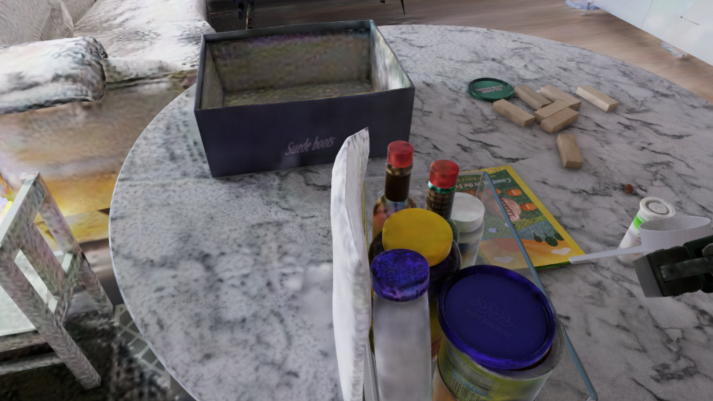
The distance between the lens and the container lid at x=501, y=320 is 34 centimeters.
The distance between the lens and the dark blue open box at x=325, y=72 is 88 centimeters.
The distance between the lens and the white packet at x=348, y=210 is 28 centimeters.
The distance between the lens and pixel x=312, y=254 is 56 centimeters.
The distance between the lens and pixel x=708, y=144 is 74 centimeters.
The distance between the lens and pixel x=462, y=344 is 32 centimeters.
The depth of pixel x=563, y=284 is 52 centimeters.
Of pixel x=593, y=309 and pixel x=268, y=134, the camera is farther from pixel x=268, y=134.
